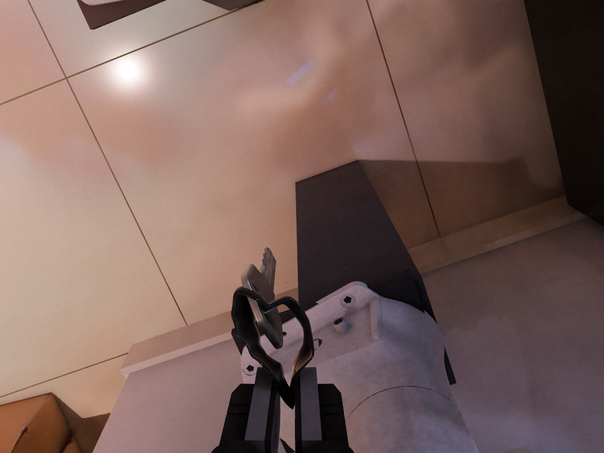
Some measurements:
- the surface at <203, 229> depth value: 1228 mm.
- the silver key near <248, 302> z distance from camera: 169 mm.
- the surface at <181, 220> / the silver key near <248, 302> distance: 1080 mm.
